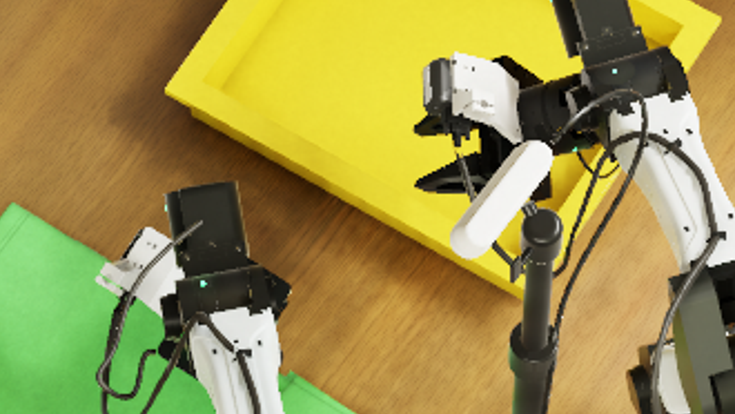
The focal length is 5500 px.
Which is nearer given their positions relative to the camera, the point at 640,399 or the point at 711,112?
the point at 640,399

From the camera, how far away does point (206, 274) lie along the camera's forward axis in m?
4.129

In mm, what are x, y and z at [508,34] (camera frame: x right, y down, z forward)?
(117, -143, 4561)

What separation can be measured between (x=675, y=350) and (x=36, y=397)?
64.0 centimetres

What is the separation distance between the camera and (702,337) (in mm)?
3963

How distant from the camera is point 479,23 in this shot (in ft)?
14.980

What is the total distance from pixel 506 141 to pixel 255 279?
241mm

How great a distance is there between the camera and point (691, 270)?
155.78 inches

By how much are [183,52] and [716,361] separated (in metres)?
0.756

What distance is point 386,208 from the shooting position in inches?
174.60

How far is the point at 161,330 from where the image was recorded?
4449 mm

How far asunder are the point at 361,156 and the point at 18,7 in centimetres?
32.0

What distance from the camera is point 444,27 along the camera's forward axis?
456.5cm

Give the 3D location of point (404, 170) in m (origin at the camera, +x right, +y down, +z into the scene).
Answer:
(0.030, -0.030, 4.508)

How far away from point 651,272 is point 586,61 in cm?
35.0

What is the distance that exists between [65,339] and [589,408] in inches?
16.79

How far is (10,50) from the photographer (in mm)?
4567

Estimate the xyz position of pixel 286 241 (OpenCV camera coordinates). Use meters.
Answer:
(-0.066, 0.028, 4.487)

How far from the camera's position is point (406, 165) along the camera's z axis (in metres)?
4.510
